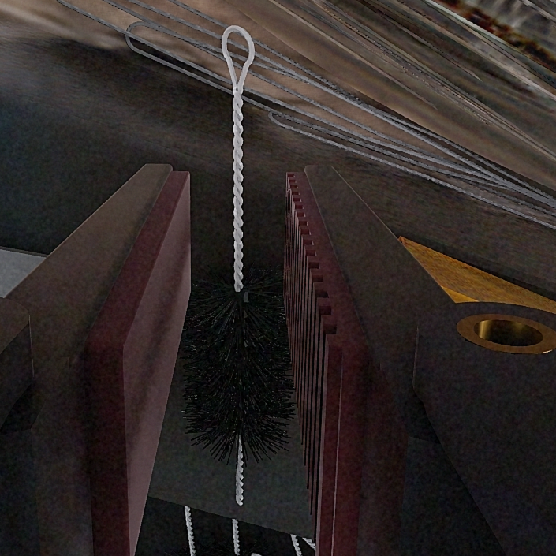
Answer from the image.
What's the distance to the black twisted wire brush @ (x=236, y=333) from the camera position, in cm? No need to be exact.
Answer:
16
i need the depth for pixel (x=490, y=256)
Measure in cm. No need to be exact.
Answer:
17
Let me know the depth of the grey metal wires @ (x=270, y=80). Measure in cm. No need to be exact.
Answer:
19
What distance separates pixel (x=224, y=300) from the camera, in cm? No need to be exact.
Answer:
16
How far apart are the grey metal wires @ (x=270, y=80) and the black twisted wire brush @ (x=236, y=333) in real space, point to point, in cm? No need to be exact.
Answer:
7
